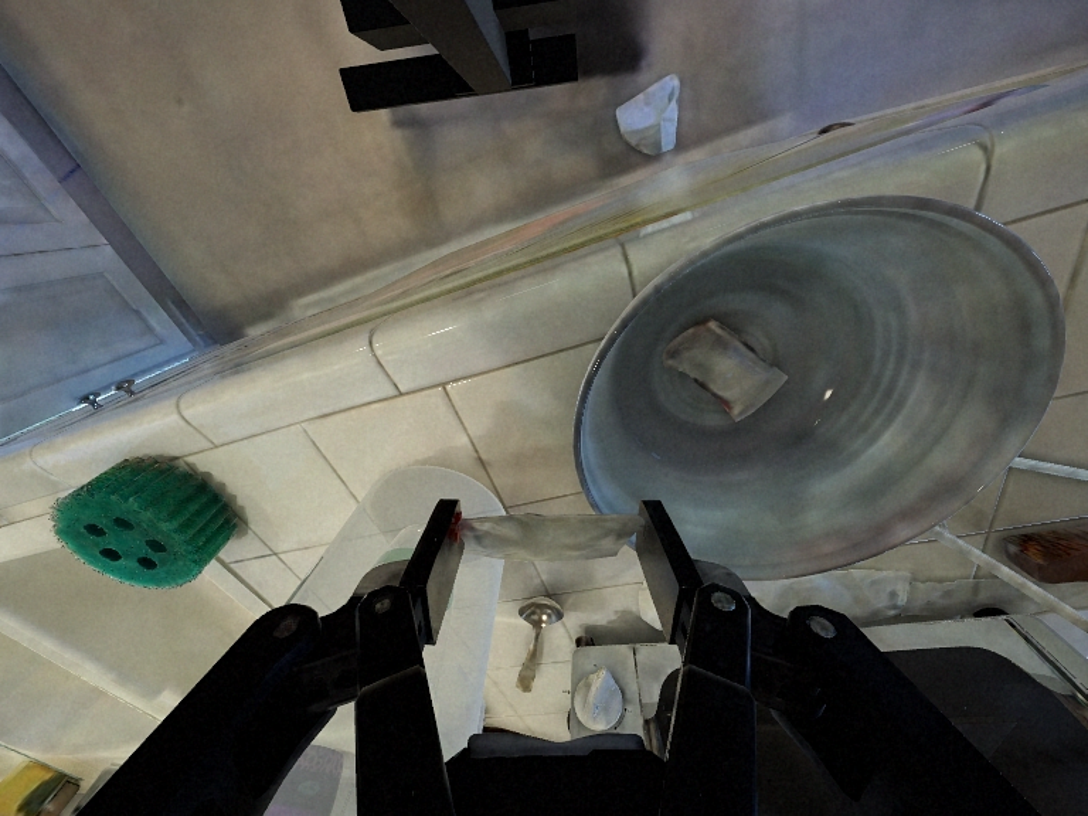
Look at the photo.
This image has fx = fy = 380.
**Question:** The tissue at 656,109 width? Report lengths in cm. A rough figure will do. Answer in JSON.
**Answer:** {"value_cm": 14}

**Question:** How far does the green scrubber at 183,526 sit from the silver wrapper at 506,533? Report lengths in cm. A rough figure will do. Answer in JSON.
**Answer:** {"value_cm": 30}

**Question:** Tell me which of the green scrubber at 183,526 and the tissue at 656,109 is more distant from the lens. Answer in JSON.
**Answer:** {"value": "tissue"}

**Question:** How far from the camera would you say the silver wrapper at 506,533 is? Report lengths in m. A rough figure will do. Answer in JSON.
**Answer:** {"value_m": 0.13}

